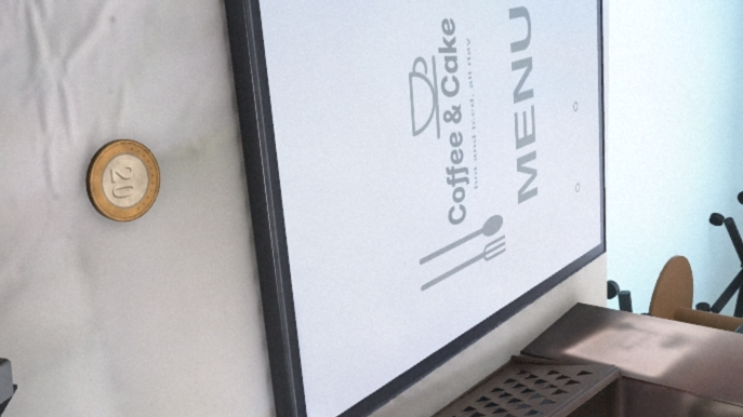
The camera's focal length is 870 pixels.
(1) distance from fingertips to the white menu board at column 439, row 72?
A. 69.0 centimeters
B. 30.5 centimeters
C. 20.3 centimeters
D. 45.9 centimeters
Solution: B
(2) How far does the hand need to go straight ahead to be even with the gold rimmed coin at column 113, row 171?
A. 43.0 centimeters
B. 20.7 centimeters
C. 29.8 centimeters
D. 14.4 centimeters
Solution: D
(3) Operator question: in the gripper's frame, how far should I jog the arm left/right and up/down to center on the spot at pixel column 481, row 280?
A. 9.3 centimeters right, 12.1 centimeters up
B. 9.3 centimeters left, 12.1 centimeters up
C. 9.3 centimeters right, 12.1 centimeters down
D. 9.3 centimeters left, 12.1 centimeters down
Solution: C
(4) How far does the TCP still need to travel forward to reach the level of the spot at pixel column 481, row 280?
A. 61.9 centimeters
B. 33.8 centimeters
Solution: B
